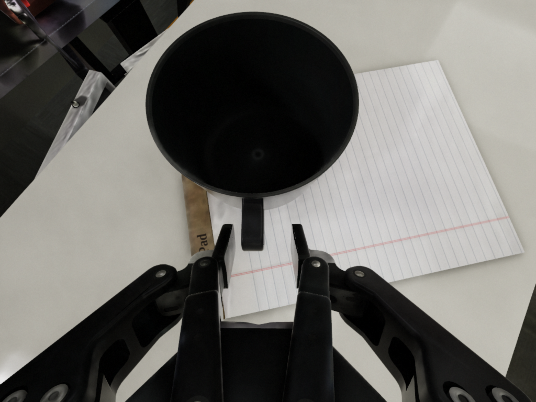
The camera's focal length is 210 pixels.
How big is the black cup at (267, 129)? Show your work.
Real size: about 13.9 cm
Opposite edges: (168, 47), (322, 174)
Size in pixels = sqrt((322 - 168)^2 + (174 - 47)^2) = 200 px
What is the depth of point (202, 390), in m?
0.05
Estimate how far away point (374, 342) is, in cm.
8.8
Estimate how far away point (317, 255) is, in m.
0.11
